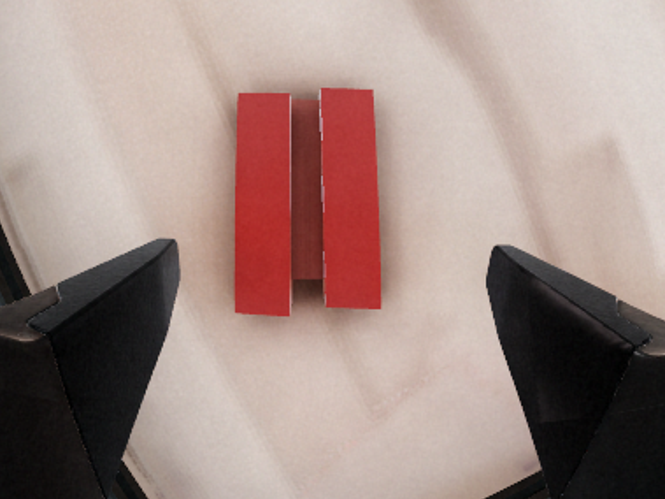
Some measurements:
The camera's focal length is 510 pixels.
How far does the spot at 353,94 lie from the point of view of this shot? (in meters) -> 0.142
What's the depth to the spot at 90,28? (in meters) -> 0.152
Which one is more in the foreground, the spot at 567,192 or the spot at 590,436? -> spot at 590,436
How far away from the viewer does the spot at 100,79 sit? (in meters) -> 0.155
If I drew a straight line from the spot at 100,79 to the spot at 269,67, how long would it be? (in meters) -> 0.060
Tell me how far it is between the spot at 90,28 and the spot at 71,71. (in meters) -> 0.017
For this image, determine the depth of the spot at 269,67. (in meters) -> 0.158
How much distance separates the camera from the spot at 71,71? (in meters) -> 0.154
